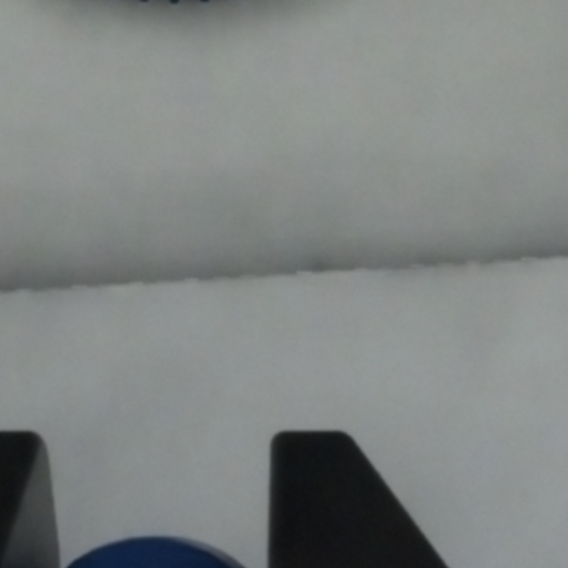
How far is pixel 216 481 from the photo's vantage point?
0.474ft

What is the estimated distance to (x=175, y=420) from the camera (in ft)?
0.477

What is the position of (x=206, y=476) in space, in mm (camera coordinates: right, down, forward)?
(-7, 18, 144)

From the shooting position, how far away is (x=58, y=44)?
0.166 metres

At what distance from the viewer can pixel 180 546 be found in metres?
0.075

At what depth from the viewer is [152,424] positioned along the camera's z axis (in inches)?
5.72

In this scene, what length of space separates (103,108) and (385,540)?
0.342ft

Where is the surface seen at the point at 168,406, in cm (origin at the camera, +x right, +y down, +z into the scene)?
(-1.1, 1.2, 14.6)

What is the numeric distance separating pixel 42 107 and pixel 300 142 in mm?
27

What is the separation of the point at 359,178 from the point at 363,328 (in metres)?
0.022

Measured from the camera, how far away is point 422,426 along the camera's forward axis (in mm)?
145

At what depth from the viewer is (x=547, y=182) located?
16.3 cm

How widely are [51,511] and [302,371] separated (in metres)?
0.067

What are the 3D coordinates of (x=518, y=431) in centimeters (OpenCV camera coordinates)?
(2.2, 1.4, 14.5)

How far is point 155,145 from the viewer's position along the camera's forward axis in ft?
0.537

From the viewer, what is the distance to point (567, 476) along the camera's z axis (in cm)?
14.4
